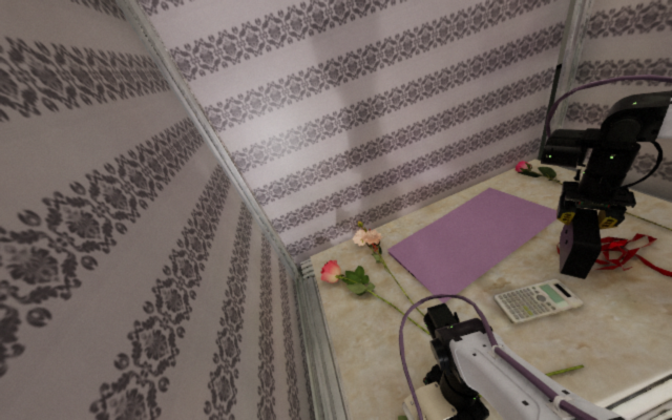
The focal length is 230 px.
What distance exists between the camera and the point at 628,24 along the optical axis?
67.4cm

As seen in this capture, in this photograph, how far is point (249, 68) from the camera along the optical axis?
615mm

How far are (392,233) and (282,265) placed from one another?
0.456m

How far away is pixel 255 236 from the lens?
0.734 meters

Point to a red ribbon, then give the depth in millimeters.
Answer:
[613,245], 644 millimeters

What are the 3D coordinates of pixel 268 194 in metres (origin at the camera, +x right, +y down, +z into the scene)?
(-0.234, -0.053, 0.803)

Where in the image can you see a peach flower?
(363,235)

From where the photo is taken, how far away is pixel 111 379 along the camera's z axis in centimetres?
20.3

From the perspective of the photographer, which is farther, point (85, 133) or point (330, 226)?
point (330, 226)

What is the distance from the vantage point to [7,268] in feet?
0.553

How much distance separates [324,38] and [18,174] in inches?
25.86

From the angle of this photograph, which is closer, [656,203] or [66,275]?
[66,275]

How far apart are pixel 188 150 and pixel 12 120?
32.0 cm

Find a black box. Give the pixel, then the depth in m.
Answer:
(586, 239), 0.487 m

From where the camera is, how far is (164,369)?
0.837ft

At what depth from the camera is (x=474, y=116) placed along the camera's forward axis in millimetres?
870

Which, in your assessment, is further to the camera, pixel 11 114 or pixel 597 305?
pixel 597 305

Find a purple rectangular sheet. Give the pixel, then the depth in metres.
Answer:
[467, 228], 0.846 metres

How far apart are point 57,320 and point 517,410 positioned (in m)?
0.379

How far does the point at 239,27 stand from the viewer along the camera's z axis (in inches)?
22.41

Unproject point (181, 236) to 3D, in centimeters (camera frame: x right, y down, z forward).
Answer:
(-25.0, 4.3, 37.6)
